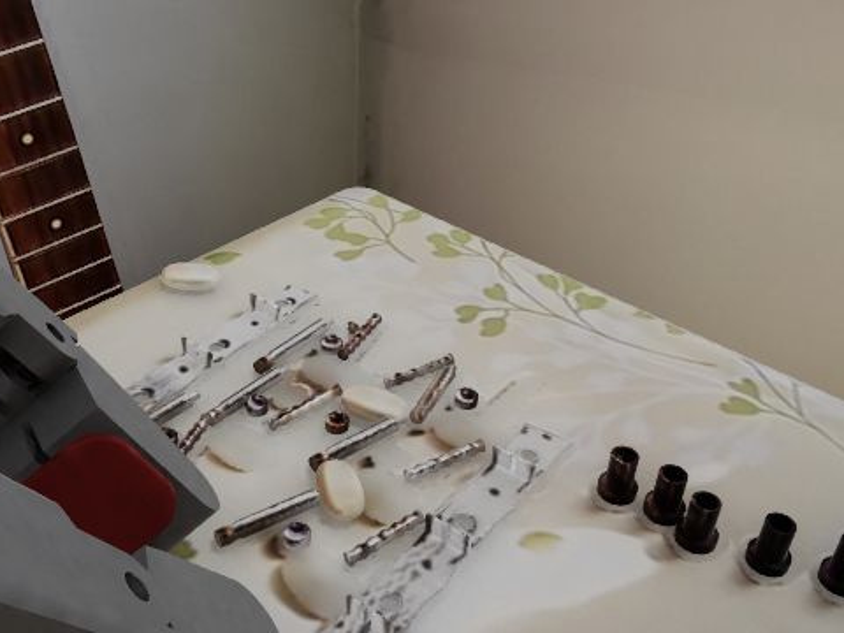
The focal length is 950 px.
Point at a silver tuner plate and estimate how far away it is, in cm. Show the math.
Pixel: (426, 579)
Edges: (425, 513), (469, 556)
Span in pixels = √((469 - 425)² + (556 - 513)²) = 62 px
True span ≈ 1.6 cm
Depth = focal length · true span / span in pixels = 950 · 1.6 / 62 = 24.5 cm
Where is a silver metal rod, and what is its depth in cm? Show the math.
Pixel: (222, 533)
Edges: (216, 539), (319, 495)
Span in pixels = √((319 - 216)² + (539 - 495)²) = 112 px
True span ≈ 3.1 cm
Depth = focal length · true span / span in pixels = 950 · 3.1 / 112 = 26.3 cm
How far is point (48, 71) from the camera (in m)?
0.430
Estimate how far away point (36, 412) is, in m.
0.215
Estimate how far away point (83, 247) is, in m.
0.486
